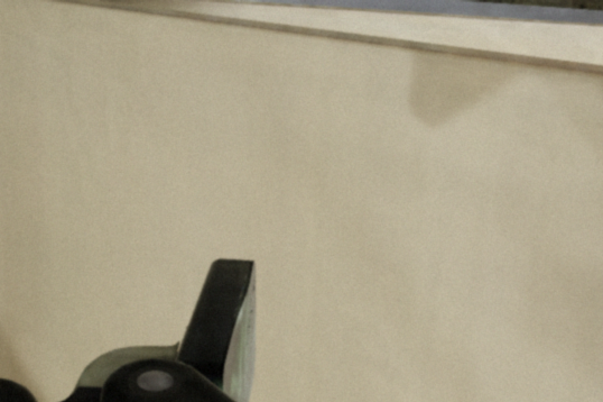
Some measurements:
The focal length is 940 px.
<question>how far ahead of the gripper tips is the spot at pixel x=156, y=228 along its axis
[m]</question>
<answer>0.089 meters</answer>
<question>In the wrist camera, up or down from the end effector centerline, how far is the spot at pixel x=35, y=37? [m]</question>
<answer>0.021 meters up</answer>
<question>What side-to-side motion aligns the claw with the spot at pixel x=35, y=37? [m]</question>
<answer>0.124 meters to the left</answer>
<question>What depth would a depth sensor at the camera report for the spot at pixel x=504, y=237? [m]</question>
<answer>0.192 meters</answer>
<question>Report the distance the spot at pixel x=35, y=37 lies ahead of the fingertips along the gripper's heading. [m]</question>
<answer>0.129 meters</answer>
<question>Estimate how far the spot at pixel x=504, y=237 sits to the left or right of the gripper tips. [m]</question>
<answer>0.004 meters to the right</answer>
